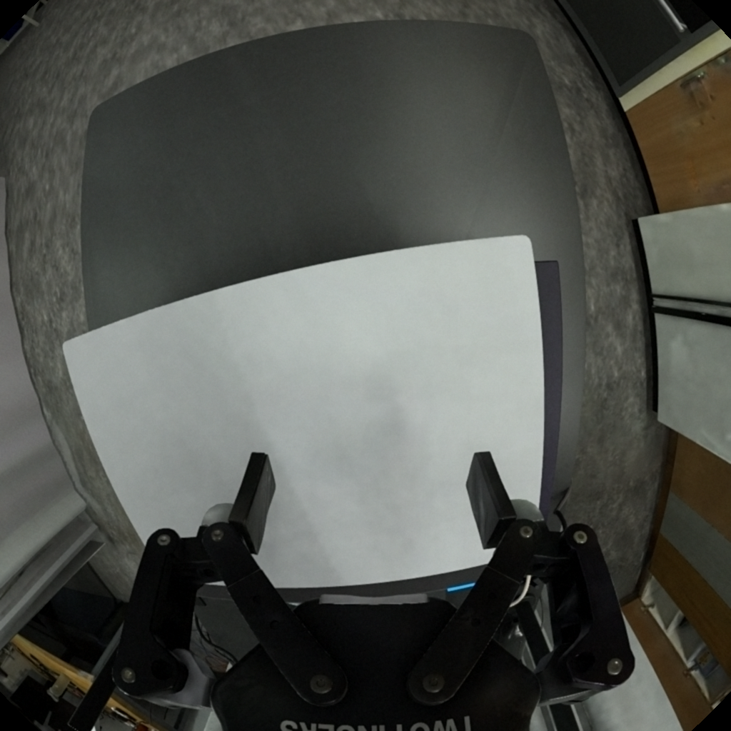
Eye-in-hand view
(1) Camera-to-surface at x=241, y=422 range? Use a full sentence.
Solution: The depth of the surface at x=241, y=422 is 19.9cm.
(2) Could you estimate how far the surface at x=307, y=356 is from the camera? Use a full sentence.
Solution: The surface at x=307, y=356 sits 18.8cm from the camera.
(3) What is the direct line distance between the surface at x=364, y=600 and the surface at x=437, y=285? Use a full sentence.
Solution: Going straight from the surface at x=364, y=600 to the surface at x=437, y=285 covers 15.2cm.
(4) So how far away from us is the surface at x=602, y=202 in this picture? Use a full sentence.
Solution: From where the picture was taken, the surface at x=602, y=202 is about 98.8cm away.
